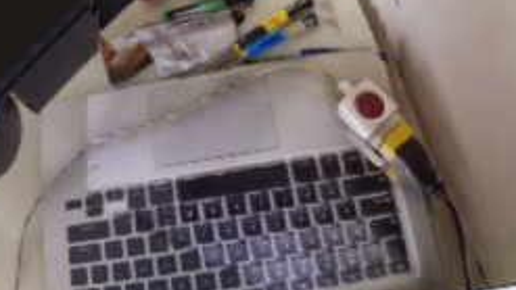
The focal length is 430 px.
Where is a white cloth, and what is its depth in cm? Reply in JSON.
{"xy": [178, 46], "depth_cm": 40.7}
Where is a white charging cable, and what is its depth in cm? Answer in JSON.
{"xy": [345, 84], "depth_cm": 34.7}
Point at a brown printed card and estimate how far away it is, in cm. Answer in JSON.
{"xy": [143, 59], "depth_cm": 41.0}
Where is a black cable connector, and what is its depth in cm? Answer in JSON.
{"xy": [416, 161], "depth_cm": 32.2}
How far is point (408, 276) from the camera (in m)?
0.317
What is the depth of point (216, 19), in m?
0.416
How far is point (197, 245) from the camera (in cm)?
33.6
